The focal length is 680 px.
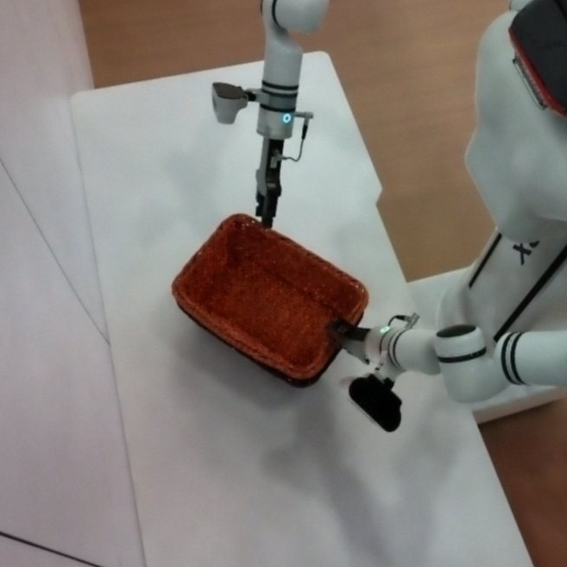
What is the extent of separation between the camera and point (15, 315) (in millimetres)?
672

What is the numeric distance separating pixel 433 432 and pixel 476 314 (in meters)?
0.561

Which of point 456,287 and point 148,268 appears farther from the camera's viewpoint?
point 456,287

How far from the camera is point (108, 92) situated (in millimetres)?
1513

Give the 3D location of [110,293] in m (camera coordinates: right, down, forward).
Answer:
(-0.325, 0.019, 1.291)

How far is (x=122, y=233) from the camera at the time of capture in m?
1.351

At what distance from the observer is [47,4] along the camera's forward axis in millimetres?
1530

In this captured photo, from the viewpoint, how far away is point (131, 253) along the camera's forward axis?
4.370 ft

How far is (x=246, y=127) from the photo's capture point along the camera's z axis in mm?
1481

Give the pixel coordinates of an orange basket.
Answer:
(194,277)

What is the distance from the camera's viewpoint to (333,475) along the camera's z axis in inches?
45.26

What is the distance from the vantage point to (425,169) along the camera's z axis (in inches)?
92.81

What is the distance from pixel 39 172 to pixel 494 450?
4.853 feet

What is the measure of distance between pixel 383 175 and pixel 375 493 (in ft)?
4.644

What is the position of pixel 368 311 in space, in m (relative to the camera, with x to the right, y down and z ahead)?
(0.162, 0.052, 1.290)

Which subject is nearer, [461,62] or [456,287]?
[456,287]

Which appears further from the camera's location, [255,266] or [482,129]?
[255,266]

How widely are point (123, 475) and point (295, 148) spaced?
29.60 inches
